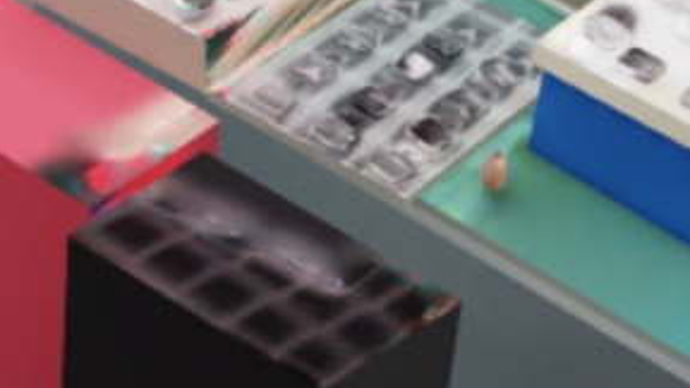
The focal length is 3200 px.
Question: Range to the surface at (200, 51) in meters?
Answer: Around 3.28 m.

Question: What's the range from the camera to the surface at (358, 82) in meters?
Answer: Around 3.33 m.

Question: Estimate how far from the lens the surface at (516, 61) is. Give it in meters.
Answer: Around 3.38 m.

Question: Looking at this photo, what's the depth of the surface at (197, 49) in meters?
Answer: Around 3.28 m.

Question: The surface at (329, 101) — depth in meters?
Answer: Around 3.30 m.

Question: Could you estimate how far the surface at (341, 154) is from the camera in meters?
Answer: Around 3.23 m.

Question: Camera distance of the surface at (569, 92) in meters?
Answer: Around 3.21 m.

